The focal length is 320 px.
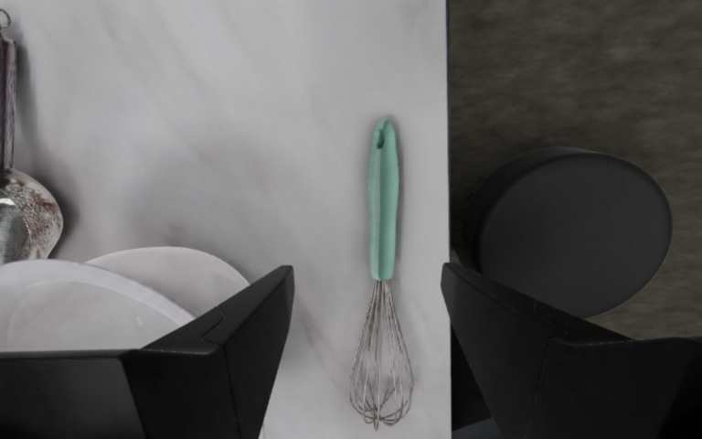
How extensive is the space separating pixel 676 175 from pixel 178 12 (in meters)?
1.219

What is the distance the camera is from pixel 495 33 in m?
0.820

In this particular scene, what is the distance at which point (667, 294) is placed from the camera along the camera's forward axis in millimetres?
994

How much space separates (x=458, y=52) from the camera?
0.844m

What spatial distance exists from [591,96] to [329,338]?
95.2 cm

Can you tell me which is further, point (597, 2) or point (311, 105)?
point (597, 2)

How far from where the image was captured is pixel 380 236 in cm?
25.9

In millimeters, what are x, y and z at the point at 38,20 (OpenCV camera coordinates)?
(-254, -162, 257)

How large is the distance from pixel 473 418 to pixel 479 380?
13.15 inches

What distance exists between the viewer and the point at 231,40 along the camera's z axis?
246mm

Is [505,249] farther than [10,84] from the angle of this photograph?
Yes

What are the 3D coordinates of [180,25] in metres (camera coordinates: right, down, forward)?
(-0.133, -0.151, 0.246)

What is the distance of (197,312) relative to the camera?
200 millimetres

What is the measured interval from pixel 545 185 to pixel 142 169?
770 mm

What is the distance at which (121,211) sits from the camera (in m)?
0.308

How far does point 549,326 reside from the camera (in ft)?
0.211

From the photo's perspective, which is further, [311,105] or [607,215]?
[607,215]

